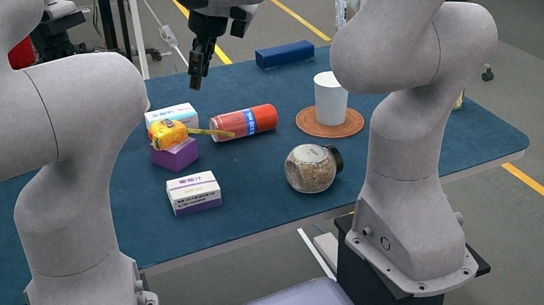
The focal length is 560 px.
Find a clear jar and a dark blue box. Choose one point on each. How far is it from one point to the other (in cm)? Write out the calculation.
Clear jar: pixel (315, 173), depth ≈ 103.1 cm
Dark blue box: pixel (299, 56), depth ≈ 157.3 cm
Offset in the image plane ≈ 28.2 cm
Depth offset = 157.3 - 103.1 = 54.2 cm
Distance = sqrt(offset in the image plane^2 + depth offset^2) = sqrt(28.2^2 + 54.2^2) = 61.1 cm
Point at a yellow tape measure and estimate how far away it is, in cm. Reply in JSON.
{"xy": [159, 137], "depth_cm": 109.6}
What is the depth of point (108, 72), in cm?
63.9
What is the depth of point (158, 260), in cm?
91.4
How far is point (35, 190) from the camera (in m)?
0.671
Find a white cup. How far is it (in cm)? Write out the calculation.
Pixel: (328, 95)
Edges: (330, 71), (333, 125)
Size in the image = sqrt((333 - 330)^2 + (125 - 71)^2) = 54 px
Real size ≈ 12.4 cm
Depth = focal length * real size / size in the image = 560 * 12.4 / 54 = 128.6 cm
